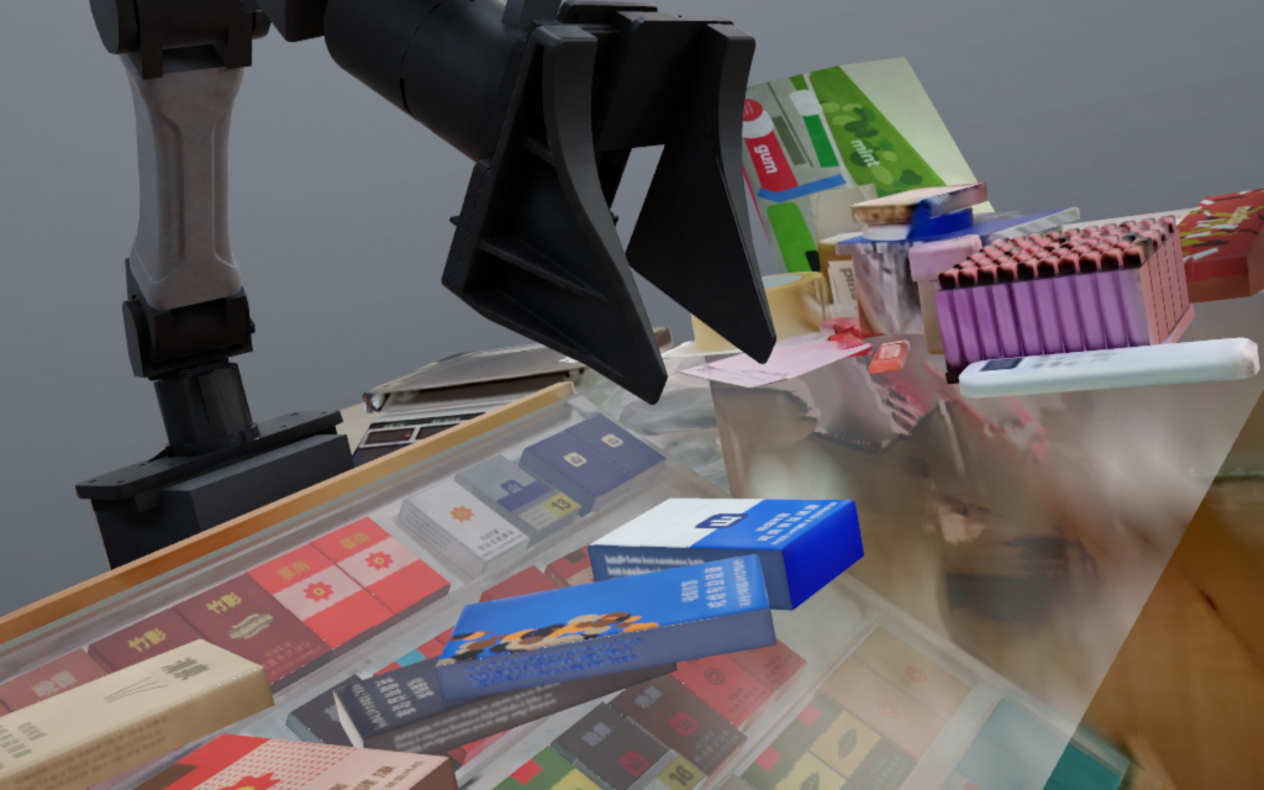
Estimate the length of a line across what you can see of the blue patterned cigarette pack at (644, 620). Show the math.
Actual size: about 9.9 cm
Edges: (440, 656), (767, 599)
Size in pixels = sqrt((767 - 440)^2 + (656 - 599)^2) = 332 px
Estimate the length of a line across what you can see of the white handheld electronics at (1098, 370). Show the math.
Actual size: about 14.4 cm
Edges: (959, 383), (1259, 356)
Size in pixels = sqrt((1259 - 959)^2 + (383 - 356)^2) = 301 px
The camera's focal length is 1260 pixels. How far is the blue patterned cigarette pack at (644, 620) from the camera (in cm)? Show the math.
Distance from the camera = focal length * actual size / size in pixels = 1260 * 9.9 / 332 = 37.6 cm
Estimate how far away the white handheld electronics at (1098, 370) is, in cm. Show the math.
Distance from the camera = focal length * actual size / size in pixels = 1260 * 14.4 / 301 = 60.3 cm
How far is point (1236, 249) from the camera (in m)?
0.799
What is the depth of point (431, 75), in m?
0.465
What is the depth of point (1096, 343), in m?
0.670
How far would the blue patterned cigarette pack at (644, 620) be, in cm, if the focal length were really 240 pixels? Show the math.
Distance from the camera = focal length * actual size / size in pixels = 240 * 9.9 / 332 = 7.2 cm
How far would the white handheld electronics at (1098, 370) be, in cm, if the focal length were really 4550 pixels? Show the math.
Distance from the camera = focal length * actual size / size in pixels = 4550 * 14.4 / 301 = 217.7 cm
